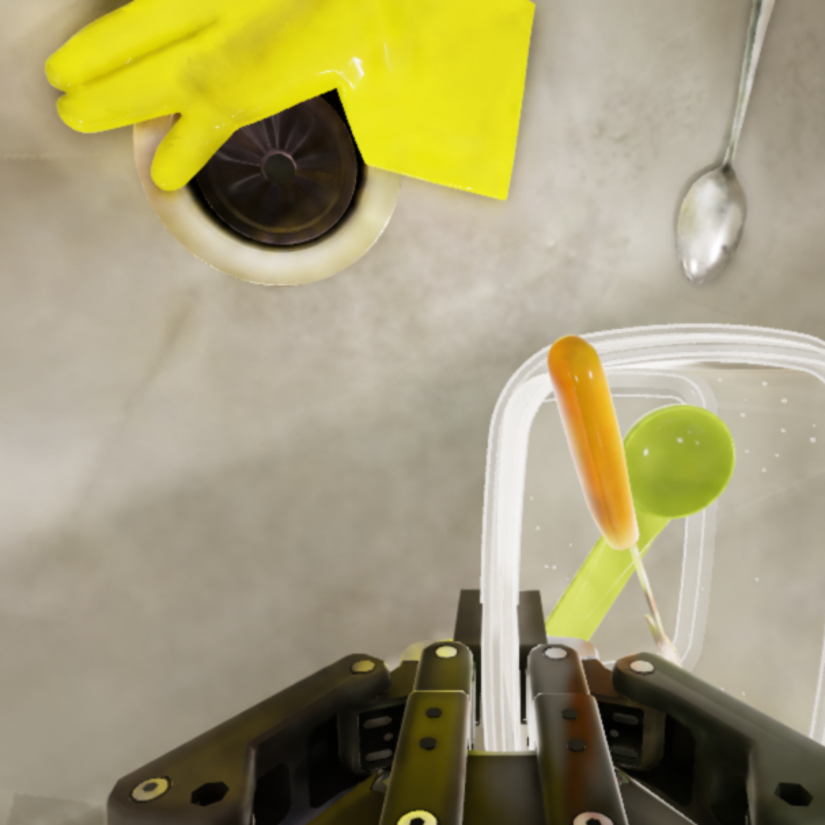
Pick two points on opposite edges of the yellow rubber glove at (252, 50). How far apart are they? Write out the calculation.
Physical span ≈ 20.0 cm
Edges: (62, 45), (527, 58)
Span in pixels = sqrt((527 - 62)^2 + (58 - 45)^2) = 465 px
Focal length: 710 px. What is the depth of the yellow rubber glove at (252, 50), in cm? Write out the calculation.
Distance = focal length * physical span / span in pixels = 710 * 20.0 / 465 = 30.5 cm
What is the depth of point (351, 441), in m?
0.372
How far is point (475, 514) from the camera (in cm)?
39.4
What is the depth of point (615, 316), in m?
0.391
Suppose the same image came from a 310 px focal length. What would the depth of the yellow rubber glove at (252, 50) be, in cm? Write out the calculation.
Distance = focal length * physical span / span in pixels = 310 * 20.0 / 465 = 13.3 cm
